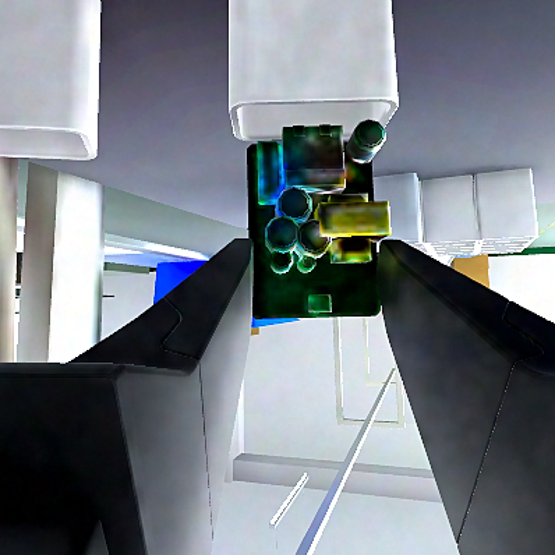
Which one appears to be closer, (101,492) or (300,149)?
(101,492)

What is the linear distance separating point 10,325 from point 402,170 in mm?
267

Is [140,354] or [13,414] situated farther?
[140,354]

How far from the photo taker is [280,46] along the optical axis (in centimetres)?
9.7

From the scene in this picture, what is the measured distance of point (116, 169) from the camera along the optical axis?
0.304 meters

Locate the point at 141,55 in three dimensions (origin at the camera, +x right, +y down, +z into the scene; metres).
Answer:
(-0.049, -0.080, 0.162)

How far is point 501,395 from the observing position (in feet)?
0.208

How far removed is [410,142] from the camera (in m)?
0.268

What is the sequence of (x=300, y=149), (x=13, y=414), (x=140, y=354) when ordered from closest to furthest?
(x=13, y=414) → (x=140, y=354) → (x=300, y=149)

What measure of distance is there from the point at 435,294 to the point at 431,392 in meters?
0.017

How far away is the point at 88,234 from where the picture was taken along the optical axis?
13.36 inches

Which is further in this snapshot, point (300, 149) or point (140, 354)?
point (300, 149)

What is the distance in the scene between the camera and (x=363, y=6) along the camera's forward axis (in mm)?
98

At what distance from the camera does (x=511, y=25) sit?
15.2 cm

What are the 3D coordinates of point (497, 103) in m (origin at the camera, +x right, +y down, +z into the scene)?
(0.101, -0.081, 0.216)

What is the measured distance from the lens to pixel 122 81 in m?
0.182

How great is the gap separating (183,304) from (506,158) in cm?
29.3

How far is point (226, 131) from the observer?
0.792 feet

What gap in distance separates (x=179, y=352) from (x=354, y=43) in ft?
0.246

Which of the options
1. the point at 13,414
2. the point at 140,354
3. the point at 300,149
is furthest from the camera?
the point at 300,149

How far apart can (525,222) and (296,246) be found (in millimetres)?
281

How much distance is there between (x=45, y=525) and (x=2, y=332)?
26.7cm

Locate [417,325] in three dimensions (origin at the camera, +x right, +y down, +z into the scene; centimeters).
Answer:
(2.5, 0.8, 8.7)
